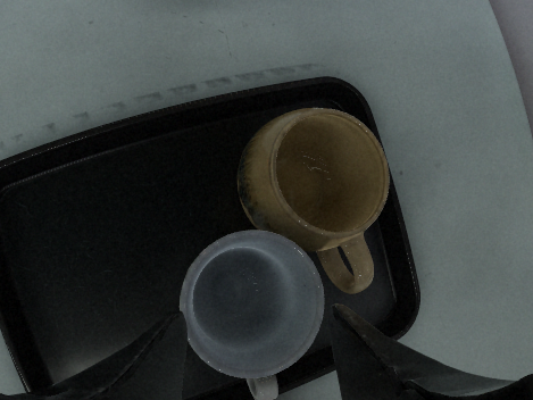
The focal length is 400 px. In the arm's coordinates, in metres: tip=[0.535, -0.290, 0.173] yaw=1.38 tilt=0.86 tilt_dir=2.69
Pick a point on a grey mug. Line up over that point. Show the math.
Grey mug: pixel (252, 292)
Spot straight below the gripper: (200, 275)
Error right in the image: about 0.040 m
Error up in the image: about -0.017 m
Image right, in the arm's axes = (cos(yaw), sin(yaw)) = (cos(1.38), sin(1.38)) = (0.190, 0.982)
Image up, in the arm's axes = (-sin(yaw), cos(yaw)) = (-0.982, 0.190)
Move = error right * image right + error up * image up = 0.040 * (0.190, 0.982) + (-0.017) * (-0.982, 0.190) = (0.024, 0.036) m
New position = tip + move = (0.535, -0.290) + (0.024, 0.036) = (0.559, -0.254) m
Distance to move = sqrt(0.024^2 + 0.036^2) = 0.043 m
Already lined up (within 0.02 m)? 0.043 >= 0.02, so no
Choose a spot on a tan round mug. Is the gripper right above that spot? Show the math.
Tan round mug: pixel (334, 153)
Spot straight below the gripper: (200, 275)
Error right in the image: about 0.115 m
Error up in the image: about 0.091 m
Image right, in the arm's axes = (cos(yaw), sin(yaw)) = (cos(1.38), sin(1.38)) = (0.190, 0.982)
Image up, in the arm's axes = (-sin(yaw), cos(yaw)) = (-0.982, 0.190)
Move = error right * image right + error up * image up = 0.115 * (0.190, 0.982) + 0.091 * (-0.982, 0.190) = (-0.068, 0.130) m
New position = tip + move = (0.535, -0.290) + (-0.068, 0.130) = (0.467, -0.160) m
Distance to move = sqrt((-0.068)^2 + 0.130^2) = 0.147 m
Lined up (within 0.02 m)? 0.147 >= 0.02, so no
